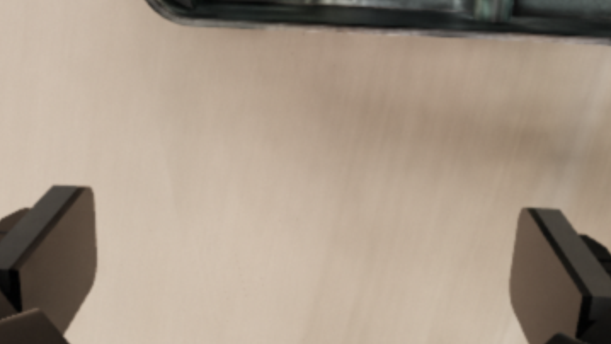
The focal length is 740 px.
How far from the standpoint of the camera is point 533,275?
0.14 metres

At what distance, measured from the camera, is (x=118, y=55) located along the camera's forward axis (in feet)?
1.04

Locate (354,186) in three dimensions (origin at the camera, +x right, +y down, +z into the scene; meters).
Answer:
(0.022, 0.006, 0.335)

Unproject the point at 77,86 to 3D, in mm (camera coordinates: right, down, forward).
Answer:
(-99, -37, 323)

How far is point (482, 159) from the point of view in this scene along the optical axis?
0.33 meters

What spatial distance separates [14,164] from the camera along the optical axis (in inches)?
13.24

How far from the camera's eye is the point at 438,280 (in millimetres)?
350

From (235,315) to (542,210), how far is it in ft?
0.78

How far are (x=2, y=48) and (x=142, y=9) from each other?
0.06 m

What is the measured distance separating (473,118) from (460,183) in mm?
31

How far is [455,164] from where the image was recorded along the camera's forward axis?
330 millimetres

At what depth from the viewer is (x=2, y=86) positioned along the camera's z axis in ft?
1.06

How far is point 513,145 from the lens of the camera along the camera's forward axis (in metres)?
0.33

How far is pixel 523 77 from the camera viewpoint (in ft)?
1.04

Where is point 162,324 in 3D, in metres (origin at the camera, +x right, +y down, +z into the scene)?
(-0.068, 0.073, 0.363)

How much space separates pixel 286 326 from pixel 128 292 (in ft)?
0.25
